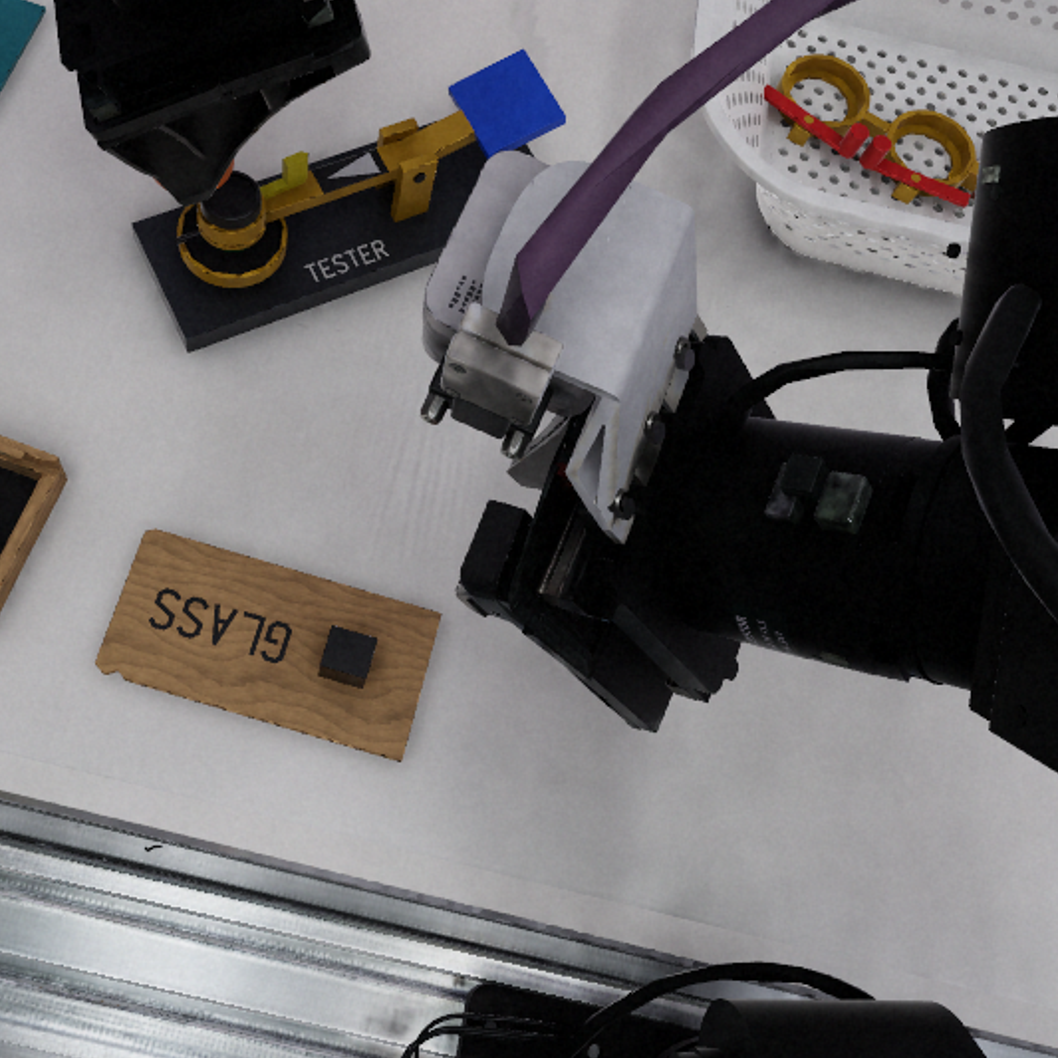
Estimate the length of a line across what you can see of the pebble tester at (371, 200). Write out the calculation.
Actual span ≈ 20.3 cm
Edge pixels: (159, 290), (565, 119)
Span in pixels = √((565 − 159)² + (290 − 119)²) = 441 px
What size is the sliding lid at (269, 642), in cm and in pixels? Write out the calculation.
Actual span ≈ 13.5 cm
Edge pixels: (119, 598), (422, 688)
Span in pixels = √((422 − 119)² + (688 − 598)²) = 316 px
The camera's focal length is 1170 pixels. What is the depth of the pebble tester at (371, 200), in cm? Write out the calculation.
Depth = focal length × actual span / span in pixels = 1170 × 20.3 / 441 = 53.9 cm
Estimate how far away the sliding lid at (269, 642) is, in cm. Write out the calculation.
Depth = focal length × actual span / span in pixels = 1170 × 13.5 / 316 = 50.0 cm
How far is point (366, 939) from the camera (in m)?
0.46
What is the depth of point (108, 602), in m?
0.50
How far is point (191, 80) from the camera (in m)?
0.39
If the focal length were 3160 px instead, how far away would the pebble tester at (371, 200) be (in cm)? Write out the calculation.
Depth = focal length × actual span / span in pixels = 3160 × 20.3 / 441 = 145.5 cm
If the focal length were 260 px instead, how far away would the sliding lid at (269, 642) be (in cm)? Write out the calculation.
Depth = focal length × actual span / span in pixels = 260 × 13.5 / 316 = 11.1 cm
